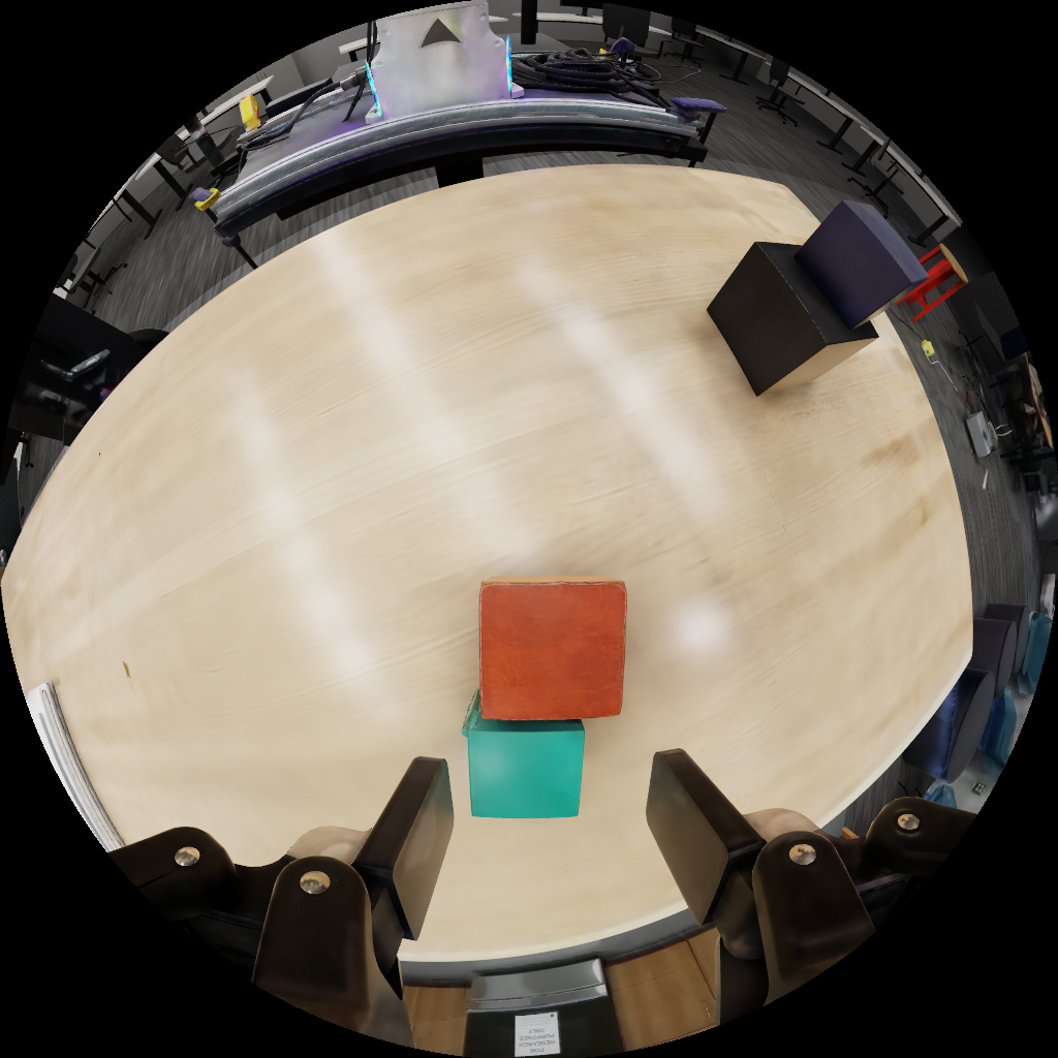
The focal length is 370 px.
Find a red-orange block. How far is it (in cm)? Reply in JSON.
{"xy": [538, 647], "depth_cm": 11.8}
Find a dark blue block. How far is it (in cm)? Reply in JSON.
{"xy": [832, 254], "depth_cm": 9.7}
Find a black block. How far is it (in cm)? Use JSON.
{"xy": [775, 350], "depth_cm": 15.0}
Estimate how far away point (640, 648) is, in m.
0.168
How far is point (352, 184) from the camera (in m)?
0.243
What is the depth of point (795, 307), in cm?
12.2
